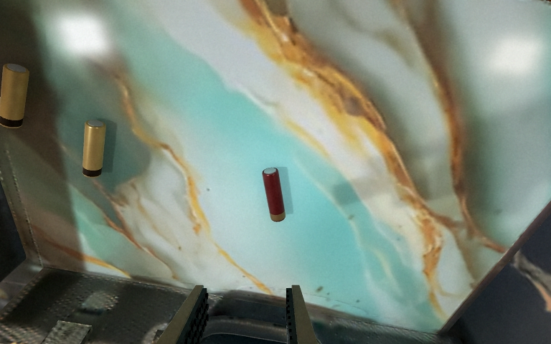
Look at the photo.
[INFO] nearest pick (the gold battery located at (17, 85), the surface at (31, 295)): gold battery located at (17, 85)
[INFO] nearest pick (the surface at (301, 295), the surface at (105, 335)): surface at (301, 295)
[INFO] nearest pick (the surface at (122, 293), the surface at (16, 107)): surface at (16, 107)
